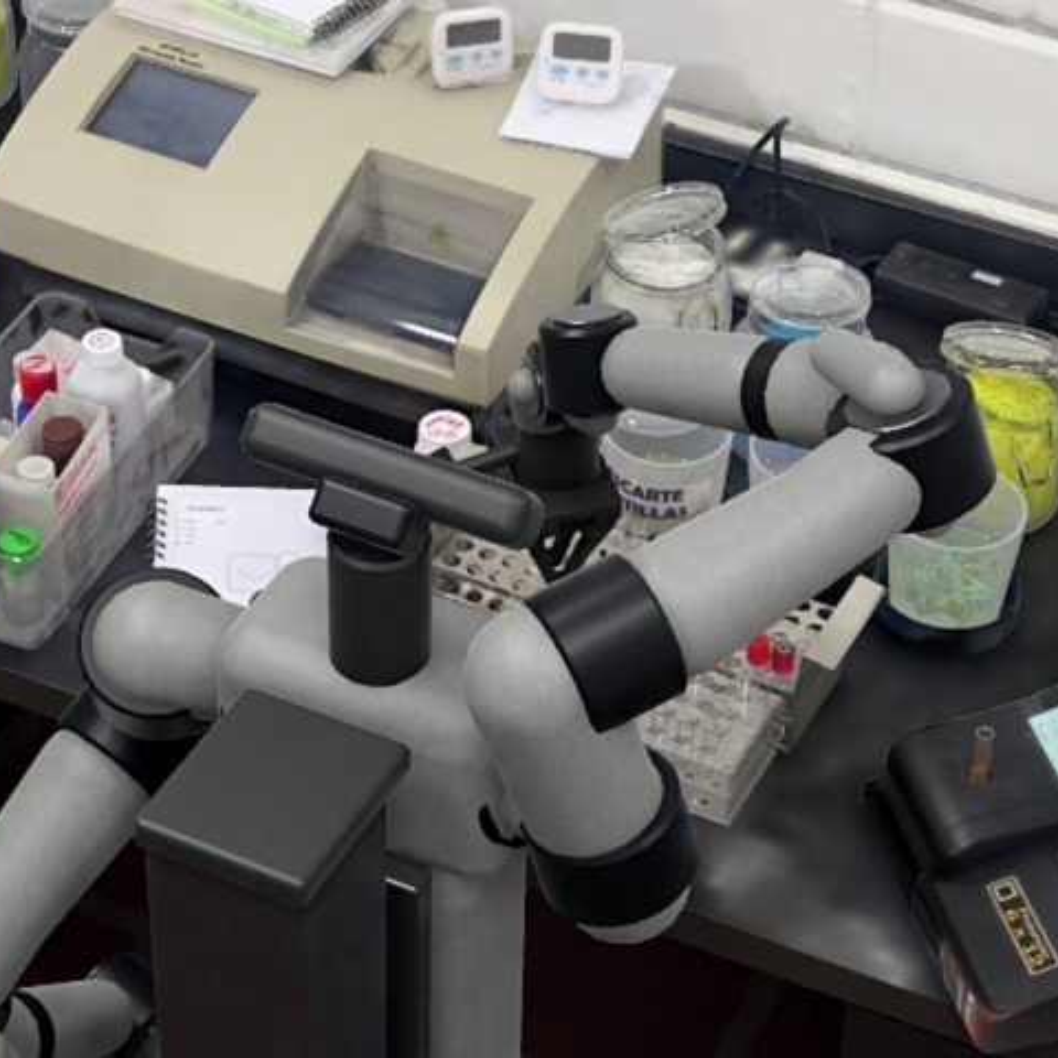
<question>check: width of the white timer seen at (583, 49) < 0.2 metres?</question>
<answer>Yes.</answer>
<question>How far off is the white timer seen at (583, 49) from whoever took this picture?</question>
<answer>Around 2.63 metres.</answer>
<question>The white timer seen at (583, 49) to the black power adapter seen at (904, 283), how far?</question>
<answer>Around 0.34 metres.</answer>
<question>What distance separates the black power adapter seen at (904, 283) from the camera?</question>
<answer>Around 2.76 metres.</answer>
